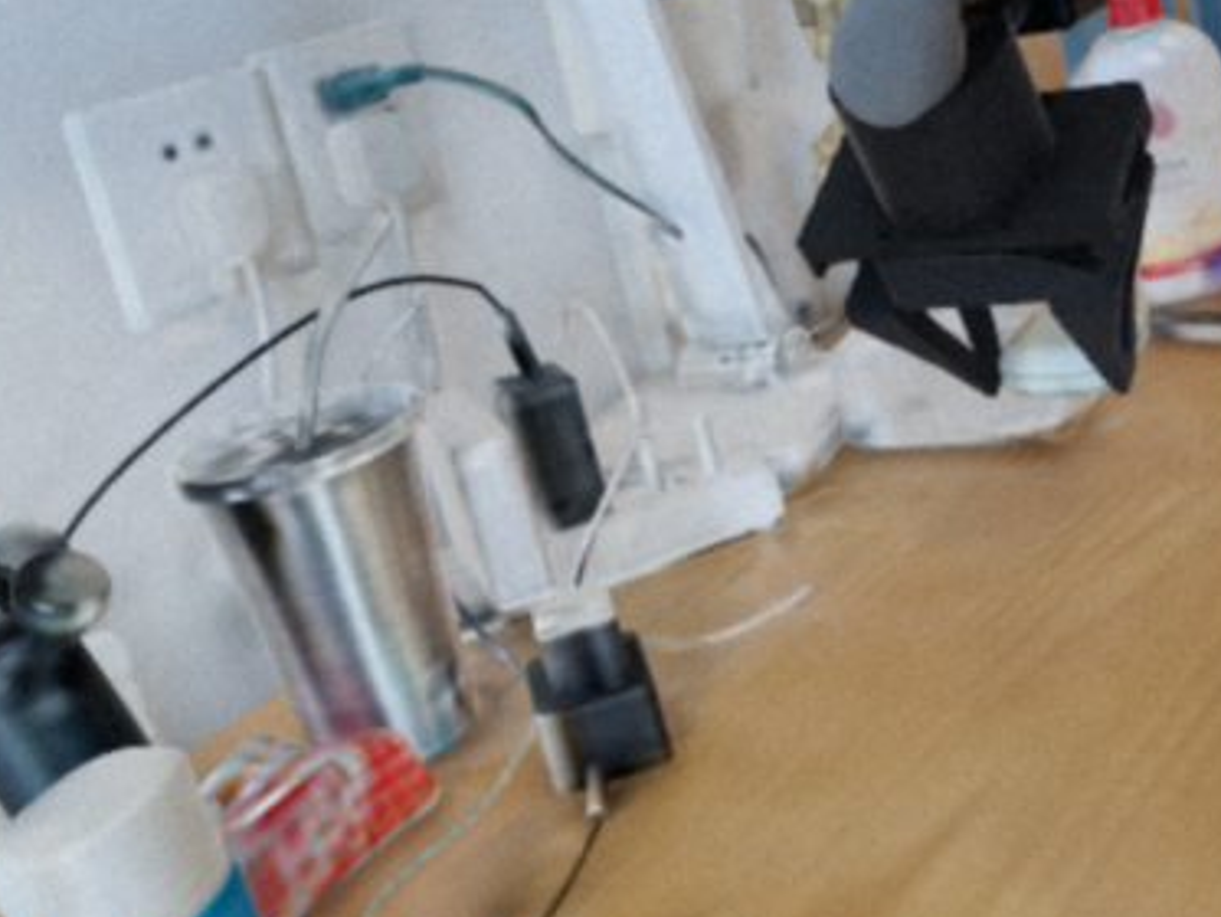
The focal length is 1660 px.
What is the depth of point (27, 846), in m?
0.322
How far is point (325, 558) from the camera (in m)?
0.546
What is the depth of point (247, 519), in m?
0.540
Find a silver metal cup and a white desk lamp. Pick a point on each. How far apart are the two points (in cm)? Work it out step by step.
Silver metal cup: at (315, 581), depth: about 54.8 cm
White desk lamp: at (761, 358), depth: about 81.6 cm
Difference across the image: about 16.9 cm
Depth difference = 81.6 - 54.8 = 26.8 cm
Straight-line distance = sqrt(difference across the image^2 + depth difference^2) = sqrt(16.9^2 + 26.8^2) = 31.7 cm
